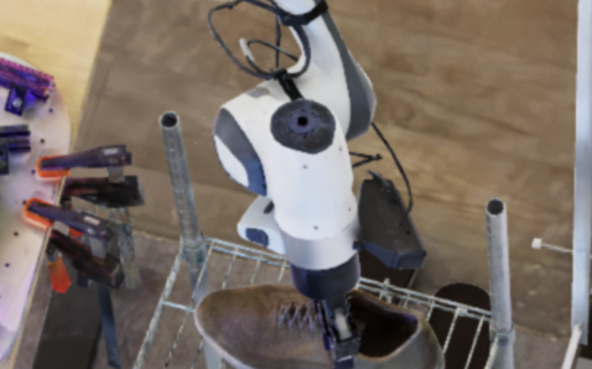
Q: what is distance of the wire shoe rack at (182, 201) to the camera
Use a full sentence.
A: In this image, the depth of the wire shoe rack at (182, 201) is roughly 4.34 m.
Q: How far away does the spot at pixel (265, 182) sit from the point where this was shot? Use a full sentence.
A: The photo places the spot at pixel (265, 182) at a depth of 4.02 m.
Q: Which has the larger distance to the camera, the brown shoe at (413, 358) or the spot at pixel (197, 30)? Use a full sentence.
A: Of the brown shoe at (413, 358) and the spot at pixel (197, 30), the one farther from the camera is the spot at pixel (197, 30).
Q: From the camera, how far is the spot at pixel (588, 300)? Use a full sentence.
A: The camera sees the spot at pixel (588, 300) at a depth of 4.89 m.
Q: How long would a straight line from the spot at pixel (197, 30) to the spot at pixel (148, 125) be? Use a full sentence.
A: The actual distance between the spot at pixel (197, 30) and the spot at pixel (148, 125) is close to 0.16 m.
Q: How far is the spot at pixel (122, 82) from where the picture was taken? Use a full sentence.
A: The camera sees the spot at pixel (122, 82) at a depth of 5.23 m.
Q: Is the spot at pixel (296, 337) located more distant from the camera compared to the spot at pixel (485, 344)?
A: no
